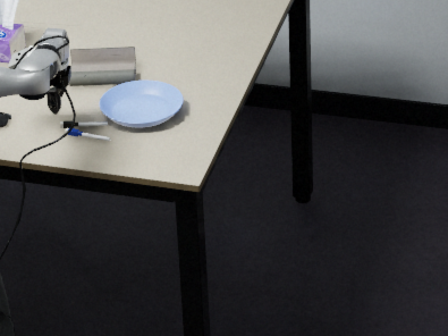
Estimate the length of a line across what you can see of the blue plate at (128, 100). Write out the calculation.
Actual size: about 18.4 cm
Edge pixels: (100, 103), (182, 103)
Size in pixels = 182 - 100 = 82 px
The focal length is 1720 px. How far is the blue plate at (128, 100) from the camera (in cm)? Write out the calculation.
Distance from the camera = focal length * actual size / size in pixels = 1720 * 18.4 / 82 = 386.0 cm
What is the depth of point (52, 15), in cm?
427.4
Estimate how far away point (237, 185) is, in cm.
494.7
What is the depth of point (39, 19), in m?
4.26
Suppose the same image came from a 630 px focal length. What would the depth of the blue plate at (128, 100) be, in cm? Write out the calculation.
Distance from the camera = focal length * actual size / size in pixels = 630 * 18.4 / 82 = 141.4 cm
